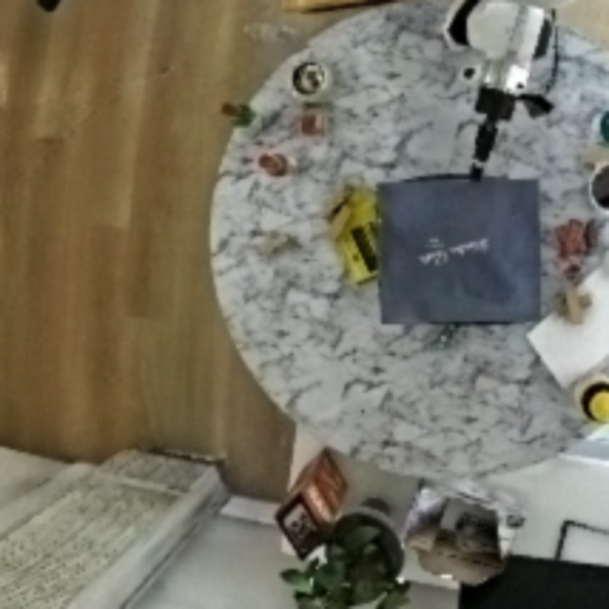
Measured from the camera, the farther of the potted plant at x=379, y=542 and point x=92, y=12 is point x=92, y=12.
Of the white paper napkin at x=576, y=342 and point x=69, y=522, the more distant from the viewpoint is point x=69, y=522.
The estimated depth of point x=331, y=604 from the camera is 1.2 meters.
